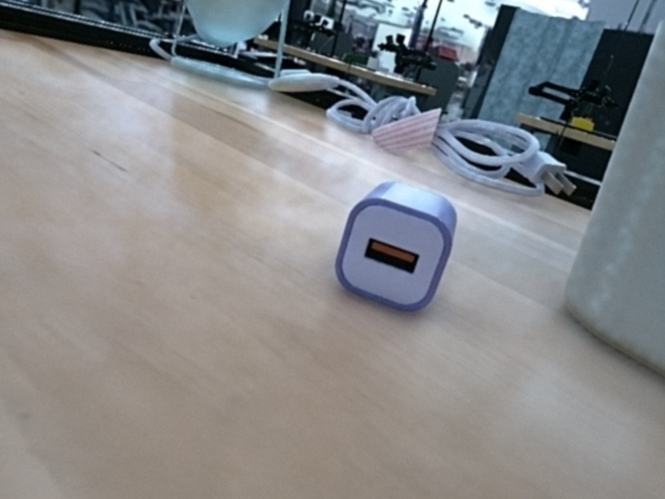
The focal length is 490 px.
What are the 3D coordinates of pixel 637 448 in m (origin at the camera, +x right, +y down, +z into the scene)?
(0.062, 0.040, 0.099)

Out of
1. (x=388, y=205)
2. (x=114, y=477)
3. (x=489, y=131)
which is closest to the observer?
(x=114, y=477)

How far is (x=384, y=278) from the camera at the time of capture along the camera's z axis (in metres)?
0.126

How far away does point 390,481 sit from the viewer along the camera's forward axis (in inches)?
2.94

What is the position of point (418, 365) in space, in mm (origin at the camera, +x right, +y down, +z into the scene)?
(19, 25, 107)

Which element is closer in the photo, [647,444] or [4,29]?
[647,444]

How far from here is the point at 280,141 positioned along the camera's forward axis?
11.63 inches

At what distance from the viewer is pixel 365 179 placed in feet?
0.852

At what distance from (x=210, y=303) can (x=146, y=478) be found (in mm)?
47

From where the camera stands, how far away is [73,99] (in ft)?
0.827

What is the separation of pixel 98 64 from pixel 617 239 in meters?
0.384

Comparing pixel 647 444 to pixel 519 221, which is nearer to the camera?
pixel 647 444

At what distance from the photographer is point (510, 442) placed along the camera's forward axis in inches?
3.57

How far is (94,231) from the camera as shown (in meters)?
0.125

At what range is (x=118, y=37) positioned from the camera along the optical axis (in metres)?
0.493

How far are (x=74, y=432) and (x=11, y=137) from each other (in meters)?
0.146

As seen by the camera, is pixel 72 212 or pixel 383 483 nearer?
pixel 383 483

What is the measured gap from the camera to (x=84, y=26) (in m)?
0.467

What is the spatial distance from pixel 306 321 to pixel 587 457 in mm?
61

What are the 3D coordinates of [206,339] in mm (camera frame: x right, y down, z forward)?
(-24, 17, 96)

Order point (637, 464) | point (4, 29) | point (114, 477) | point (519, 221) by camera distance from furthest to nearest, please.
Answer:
1. point (4, 29)
2. point (519, 221)
3. point (637, 464)
4. point (114, 477)

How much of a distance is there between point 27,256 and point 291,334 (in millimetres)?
59

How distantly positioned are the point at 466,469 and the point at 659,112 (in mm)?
103
